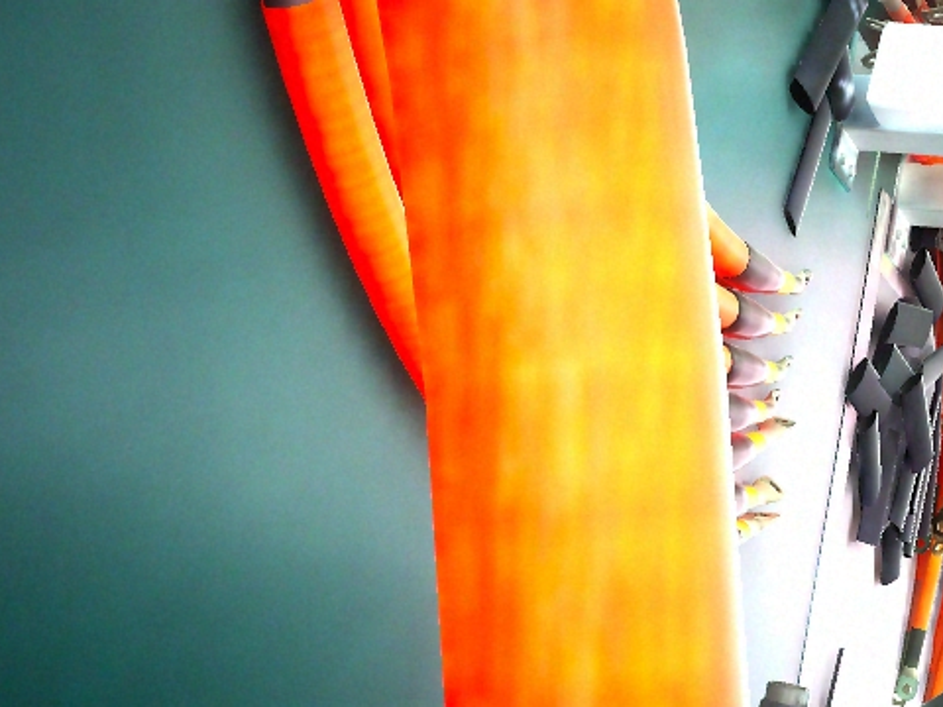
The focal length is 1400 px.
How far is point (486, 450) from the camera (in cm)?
8.0
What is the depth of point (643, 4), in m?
0.082
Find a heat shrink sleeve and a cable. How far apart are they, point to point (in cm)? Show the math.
Heat shrink sleeve: at (924, 456), depth ≈ 94.1 cm
Cable: at (745, 374), depth ≈ 64.8 cm
Gap across the image ≈ 16.9 cm
Depth gap = 94.1 - 64.8 = 29.3 cm
Straight-line distance = √(gap across the image² + depth gap²) = √(16.9² + 29.3²) = 33.8 cm
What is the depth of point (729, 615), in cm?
8.2
